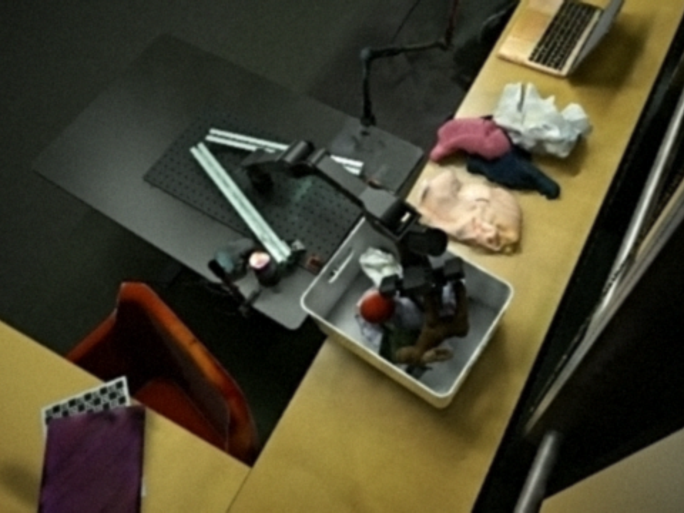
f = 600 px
[request] Estimate how far from the lens the cup at (267, 275) is. (Unit: feet) Return JSON.
[reply] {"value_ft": 4.8}
[request] Tell me the distance from the viewpoint to the laptop at (559, 42). (Unit: feet) Return JSON.
[reply] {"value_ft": 5.7}
[request] Which lies at the greater depth: the white cloth at (530, 126) or the brown plush moose at (426, 351)? Return JSON.
[reply] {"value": "white cloth"}
